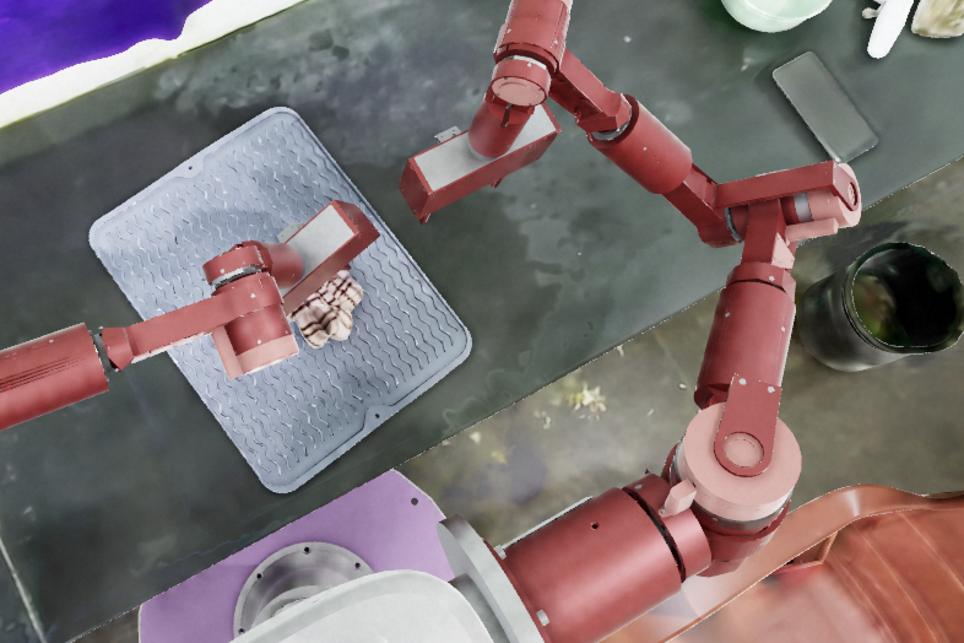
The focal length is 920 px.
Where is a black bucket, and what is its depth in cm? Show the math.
Pixel: (859, 297)
Opposite edges: (868, 250), (894, 360)
Apparent size = √((894 - 868)² + (360 - 250)²) = 113 px
Real size ≈ 23.9 cm
Distance = focal length × real size / apparent size = 920 × 23.9 / 113 = 194.6 cm
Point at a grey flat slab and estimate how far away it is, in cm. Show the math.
Pixel: (845, 136)
Opposite edges: (791, 61), (858, 154)
Apparent size = √((858 - 791)² + (154 - 61)²) = 115 px
Real size ≈ 15.4 cm
Distance = focal length × real size / apparent size = 920 × 15.4 / 115 = 123.2 cm
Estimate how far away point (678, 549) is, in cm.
69.2
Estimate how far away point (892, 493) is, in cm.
128.3
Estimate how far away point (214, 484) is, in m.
1.042
